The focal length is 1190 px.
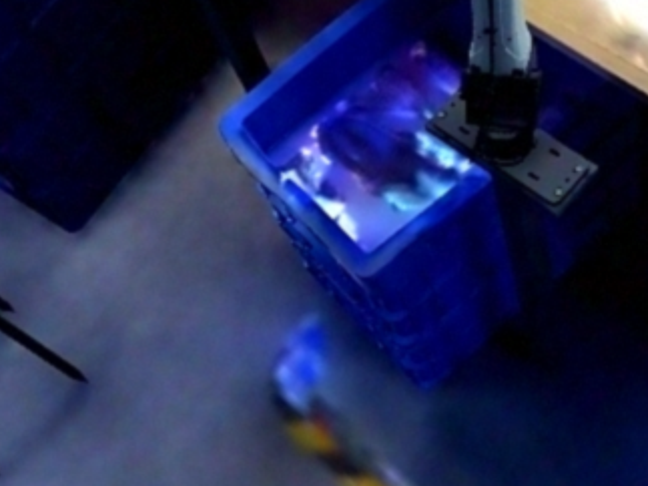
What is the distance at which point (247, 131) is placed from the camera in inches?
71.75

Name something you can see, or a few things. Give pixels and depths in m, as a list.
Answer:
- crates [428, 358]: 2.032 m

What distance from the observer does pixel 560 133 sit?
5.862 ft

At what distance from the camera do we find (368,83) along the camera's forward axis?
1.91m

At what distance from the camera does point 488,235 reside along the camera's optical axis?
1861 millimetres

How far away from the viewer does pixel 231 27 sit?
1.91 meters

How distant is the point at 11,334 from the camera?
6.837 feet

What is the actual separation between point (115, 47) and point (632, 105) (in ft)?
3.27

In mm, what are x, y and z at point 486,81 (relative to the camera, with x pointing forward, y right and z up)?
(1326, 183, 181)

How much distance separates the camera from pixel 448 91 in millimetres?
1862

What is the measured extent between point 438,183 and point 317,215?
0.21m

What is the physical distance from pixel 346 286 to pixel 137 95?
0.69 meters

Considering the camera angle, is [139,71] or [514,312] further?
[139,71]

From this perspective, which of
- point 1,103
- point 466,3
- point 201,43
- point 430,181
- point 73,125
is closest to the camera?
point 430,181

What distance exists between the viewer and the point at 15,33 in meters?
2.06

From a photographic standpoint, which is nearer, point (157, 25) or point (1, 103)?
point (1, 103)

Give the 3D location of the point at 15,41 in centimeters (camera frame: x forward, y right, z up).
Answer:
(206.6, -53.4, 34.9)

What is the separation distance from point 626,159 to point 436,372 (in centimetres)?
49.4
